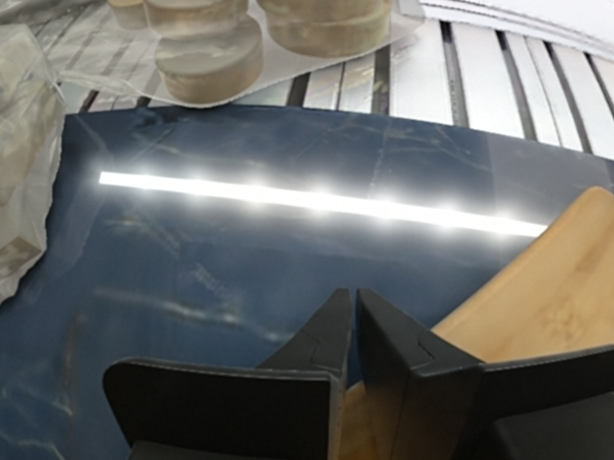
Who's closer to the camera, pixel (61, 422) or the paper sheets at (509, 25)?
Pixel (61, 422)
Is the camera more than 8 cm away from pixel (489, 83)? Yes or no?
Yes
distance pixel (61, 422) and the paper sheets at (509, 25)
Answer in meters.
0.330 m
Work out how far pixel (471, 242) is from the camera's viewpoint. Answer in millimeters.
129 mm
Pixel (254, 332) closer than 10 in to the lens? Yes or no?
Yes
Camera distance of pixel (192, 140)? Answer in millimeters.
151 mm
